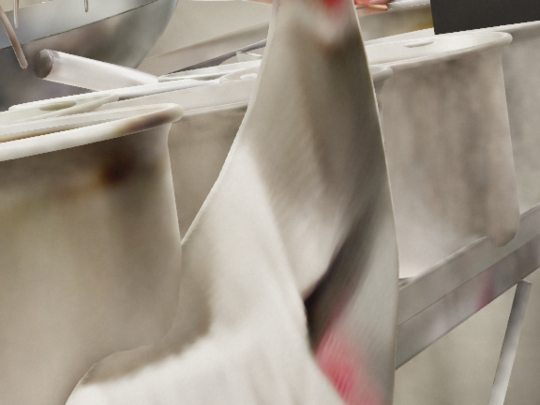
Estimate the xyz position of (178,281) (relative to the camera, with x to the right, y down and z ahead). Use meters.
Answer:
(-0.030, 0.026, 0.399)

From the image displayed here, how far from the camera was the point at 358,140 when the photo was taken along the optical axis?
1.542 ft

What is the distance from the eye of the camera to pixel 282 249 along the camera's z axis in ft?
1.451

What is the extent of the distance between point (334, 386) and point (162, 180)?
11.0cm

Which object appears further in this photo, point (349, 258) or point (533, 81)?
point (533, 81)

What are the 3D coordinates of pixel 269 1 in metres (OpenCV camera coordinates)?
(0.000, -0.165, 1.003)

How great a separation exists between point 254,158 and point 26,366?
0.124m

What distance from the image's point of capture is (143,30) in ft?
4.181

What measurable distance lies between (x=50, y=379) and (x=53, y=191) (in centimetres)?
5.4

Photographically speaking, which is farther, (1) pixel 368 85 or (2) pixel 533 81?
(2) pixel 533 81

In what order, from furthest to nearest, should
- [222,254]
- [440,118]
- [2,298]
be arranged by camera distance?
[440,118], [222,254], [2,298]

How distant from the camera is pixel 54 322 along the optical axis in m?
0.351

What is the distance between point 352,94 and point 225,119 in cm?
5.0

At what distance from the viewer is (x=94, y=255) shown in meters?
0.359

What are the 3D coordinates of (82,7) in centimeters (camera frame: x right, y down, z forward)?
(-23.8, -24.9, 155.4)

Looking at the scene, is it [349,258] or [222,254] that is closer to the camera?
[222,254]

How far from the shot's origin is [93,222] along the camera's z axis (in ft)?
1.175

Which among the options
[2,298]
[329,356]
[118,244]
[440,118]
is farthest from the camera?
[440,118]

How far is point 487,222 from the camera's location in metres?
0.626

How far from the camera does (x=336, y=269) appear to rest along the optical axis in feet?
1.513

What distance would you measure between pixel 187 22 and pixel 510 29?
1.568m

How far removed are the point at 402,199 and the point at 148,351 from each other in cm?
25.8

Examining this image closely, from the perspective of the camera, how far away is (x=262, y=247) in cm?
43.4
